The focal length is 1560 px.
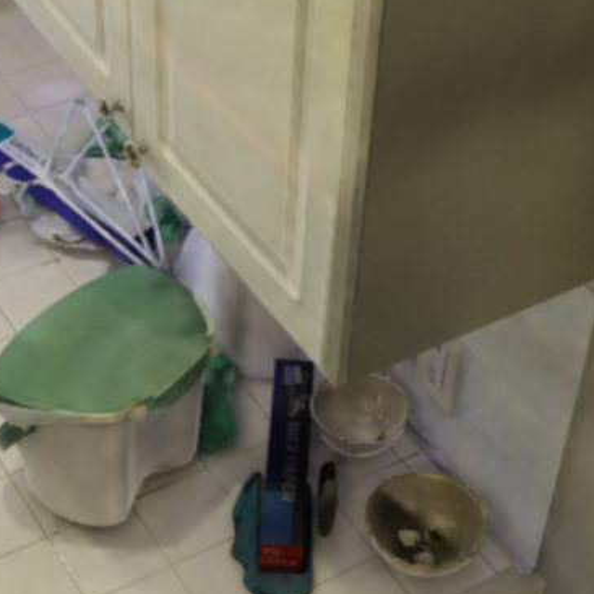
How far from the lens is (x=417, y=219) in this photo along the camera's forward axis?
1.334 meters

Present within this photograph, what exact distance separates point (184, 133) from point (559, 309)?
0.436 m

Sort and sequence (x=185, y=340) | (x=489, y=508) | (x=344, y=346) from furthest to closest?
(x=489, y=508)
(x=185, y=340)
(x=344, y=346)

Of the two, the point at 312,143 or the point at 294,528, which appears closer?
the point at 312,143

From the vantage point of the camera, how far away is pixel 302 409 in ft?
6.471

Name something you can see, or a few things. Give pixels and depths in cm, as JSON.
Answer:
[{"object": "wax paper box", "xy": [291, 427], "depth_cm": 194.9}]

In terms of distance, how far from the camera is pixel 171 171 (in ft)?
5.153

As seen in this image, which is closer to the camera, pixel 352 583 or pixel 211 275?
pixel 352 583

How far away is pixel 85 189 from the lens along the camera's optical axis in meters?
2.259

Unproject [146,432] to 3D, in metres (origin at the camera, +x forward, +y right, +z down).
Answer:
(1.857, -0.179, 0.162)

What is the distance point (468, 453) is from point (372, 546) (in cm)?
16.4

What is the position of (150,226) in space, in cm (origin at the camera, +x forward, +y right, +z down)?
(220.4, -20.8, -10.0)

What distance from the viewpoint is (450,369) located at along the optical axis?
1.865 metres

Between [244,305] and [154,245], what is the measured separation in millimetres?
286

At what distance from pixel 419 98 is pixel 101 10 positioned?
50.5cm

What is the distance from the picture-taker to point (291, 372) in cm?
202.0

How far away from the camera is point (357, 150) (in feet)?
4.063

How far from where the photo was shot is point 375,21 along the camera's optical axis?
3.800 ft
